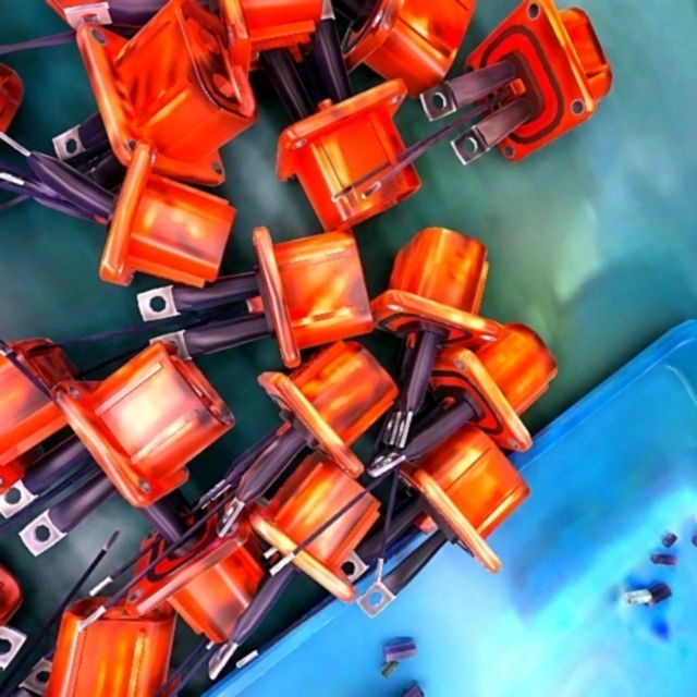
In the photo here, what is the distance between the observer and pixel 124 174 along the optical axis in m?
0.15

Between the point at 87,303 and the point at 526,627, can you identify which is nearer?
the point at 87,303

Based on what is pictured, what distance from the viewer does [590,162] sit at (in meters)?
0.19

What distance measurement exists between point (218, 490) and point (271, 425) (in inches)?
1.27

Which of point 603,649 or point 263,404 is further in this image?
point 603,649

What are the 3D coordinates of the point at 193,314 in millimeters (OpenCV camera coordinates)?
(-52, -12, 165)

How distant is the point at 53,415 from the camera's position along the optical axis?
0.424 ft

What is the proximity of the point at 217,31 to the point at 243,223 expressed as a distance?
0.180 feet

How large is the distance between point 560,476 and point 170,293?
15.7cm

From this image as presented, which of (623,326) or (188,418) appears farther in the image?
(623,326)

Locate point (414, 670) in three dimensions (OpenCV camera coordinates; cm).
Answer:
(2.5, 12.1, 18.3)

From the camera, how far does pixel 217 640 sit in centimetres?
14.1

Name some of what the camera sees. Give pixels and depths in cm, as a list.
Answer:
- connector (526, 61): 15.3 cm

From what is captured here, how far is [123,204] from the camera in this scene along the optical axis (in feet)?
0.40

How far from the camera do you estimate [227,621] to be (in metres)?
0.14

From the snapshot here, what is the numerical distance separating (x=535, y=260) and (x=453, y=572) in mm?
122

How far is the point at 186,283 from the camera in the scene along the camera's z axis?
0.473 feet

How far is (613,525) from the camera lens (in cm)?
19.5
